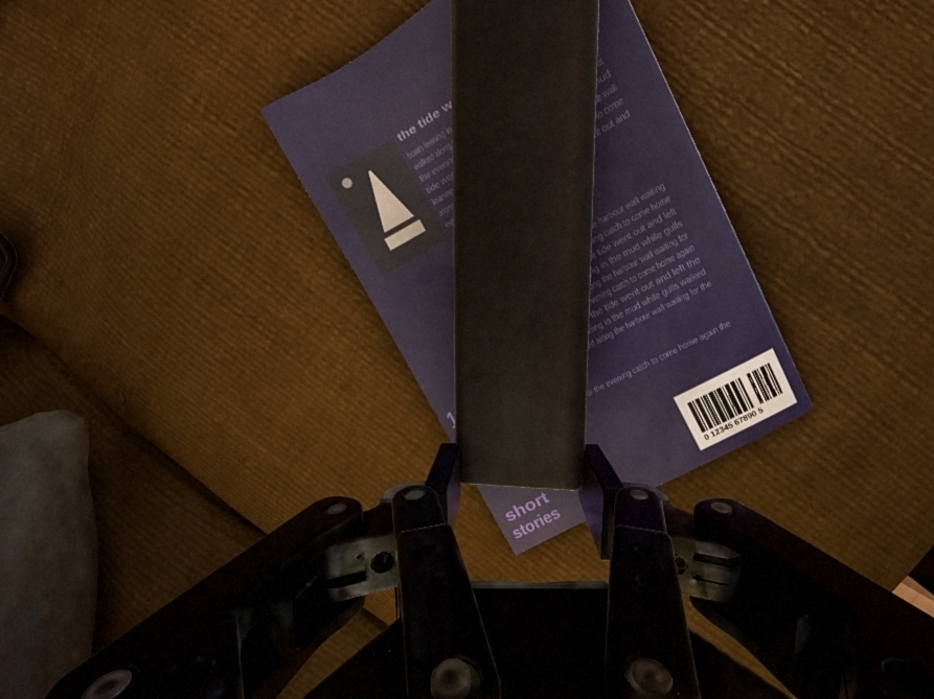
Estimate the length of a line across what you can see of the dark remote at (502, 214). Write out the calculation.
Actual size ≈ 4.6 cm
Edge pixels: (453, 214), (593, 214)
Size in the image = 593 - 453 = 140 px
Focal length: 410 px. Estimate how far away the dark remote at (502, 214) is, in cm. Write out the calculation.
Depth = focal length × actual size / size in the image = 410 × 4.6 / 140 = 13.5 cm
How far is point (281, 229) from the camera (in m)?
0.205
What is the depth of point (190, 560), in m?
0.241
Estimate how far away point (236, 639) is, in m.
0.064
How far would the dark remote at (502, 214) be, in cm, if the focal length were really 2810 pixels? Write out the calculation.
Depth = focal length × actual size / size in the image = 2810 × 4.6 / 140 = 92.3 cm
